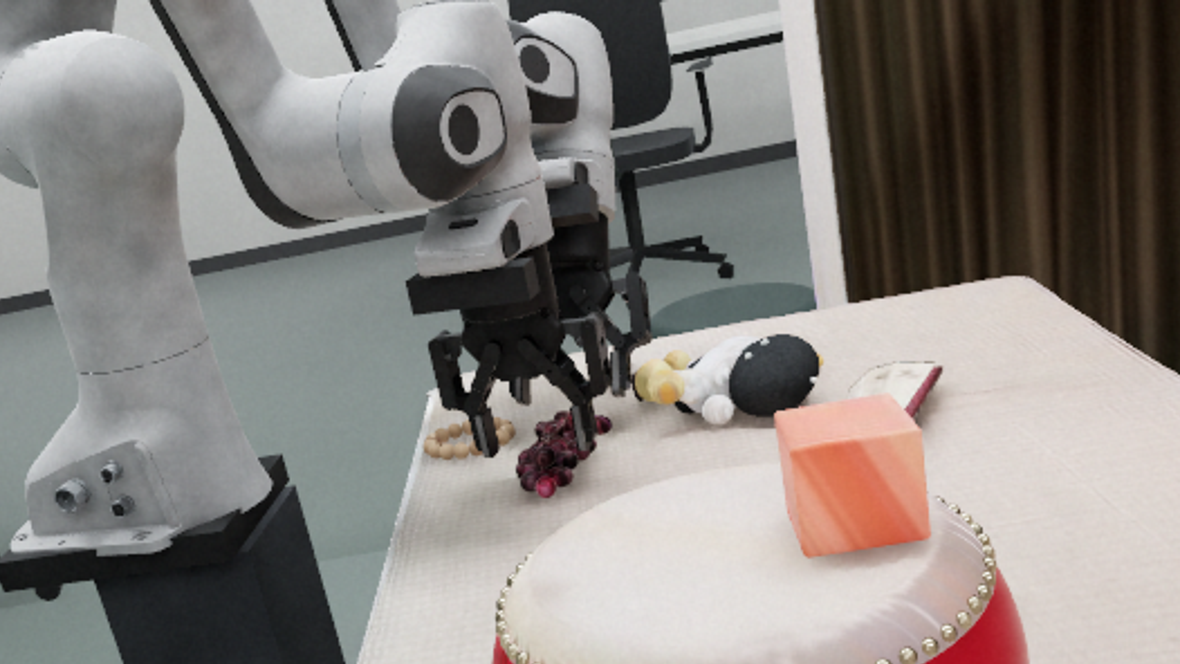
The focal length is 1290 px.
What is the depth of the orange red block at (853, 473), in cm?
56.9
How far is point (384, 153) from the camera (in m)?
0.824
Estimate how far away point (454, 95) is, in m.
0.830
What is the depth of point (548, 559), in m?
0.590
